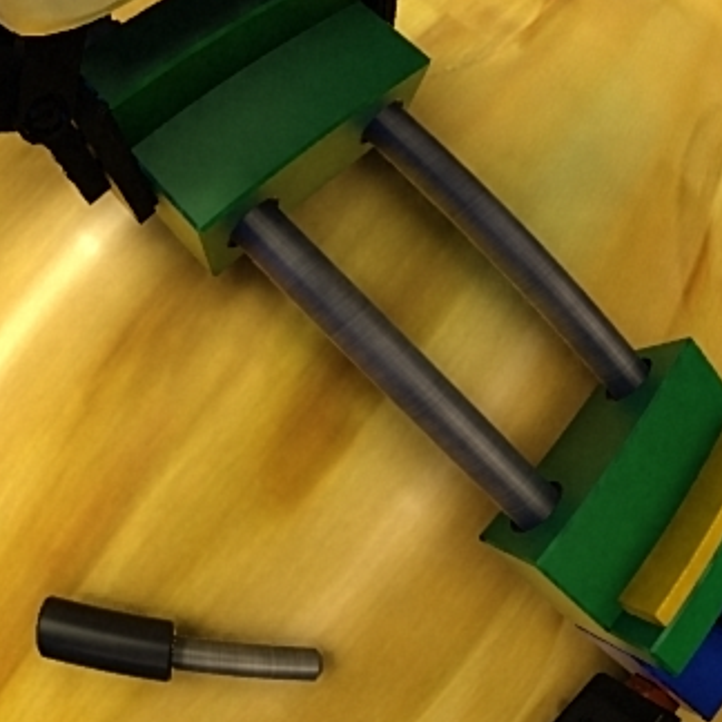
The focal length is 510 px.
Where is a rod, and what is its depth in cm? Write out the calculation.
Location: (284, 250)
Edges: (376, 385), (416, 345)
Apparent size = sqrt((416 - 376)**2 + (385 - 345)**2) = 57 px
True size ~ 1.4 cm
Distance from the camera = focal length * true size / apparent size = 510 * 1.4 / 57 = 12.5 cm
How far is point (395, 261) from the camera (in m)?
0.15
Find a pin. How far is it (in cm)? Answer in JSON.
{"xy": [90, 642], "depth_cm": 9.7}
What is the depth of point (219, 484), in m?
0.13
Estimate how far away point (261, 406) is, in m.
0.14
